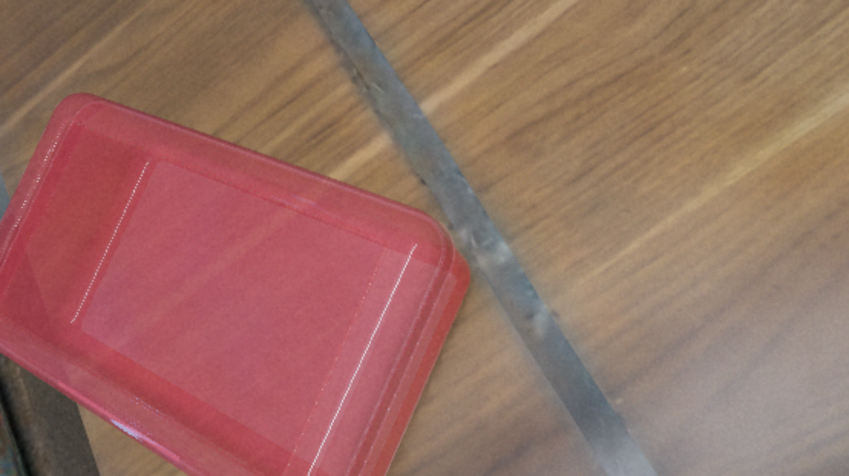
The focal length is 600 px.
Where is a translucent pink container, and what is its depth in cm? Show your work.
Location: (215, 296)
Endpoints: (145, 446), (284, 161)
Span in pixels = √((284 − 145)² + (446 − 161)²) = 317 px
True span ≈ 11.6 cm
Distance from the camera = focal length × true span / span in pixels = 600 × 11.6 / 317 = 22.0 cm
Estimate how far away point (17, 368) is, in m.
1.527
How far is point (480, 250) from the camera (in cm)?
25.3
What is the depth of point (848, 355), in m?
0.204
